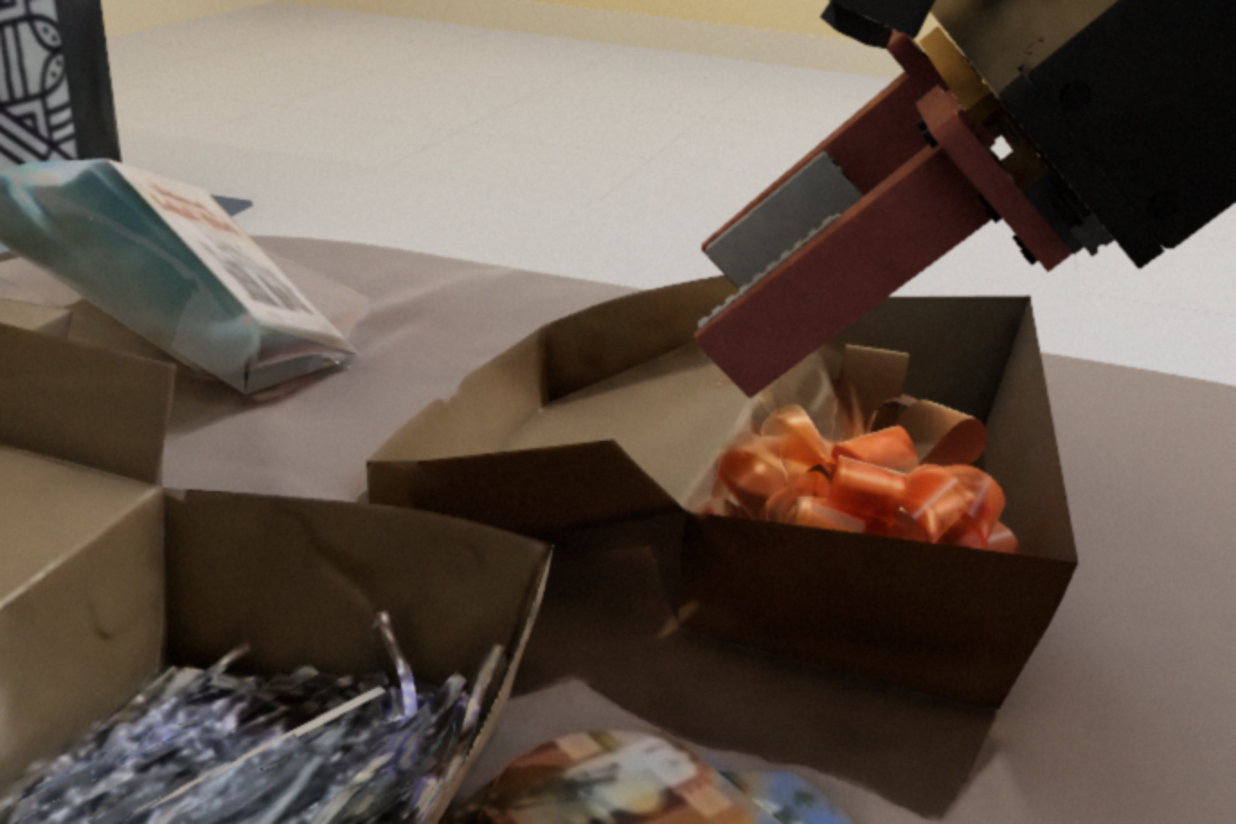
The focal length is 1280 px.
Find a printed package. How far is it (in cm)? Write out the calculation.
Position in the image: (193, 281)
Edges: (16, 165), (334, 364)
Apparent span = √((334 - 16)² + (364 - 165)²) = 375 px
Real span ≈ 14.8 cm
Distance = focal length · real span / apparent span = 1280 · 14.8 / 375 = 50.5 cm
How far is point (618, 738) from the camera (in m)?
0.339
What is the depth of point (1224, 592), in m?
0.436
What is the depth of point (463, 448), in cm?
46.5
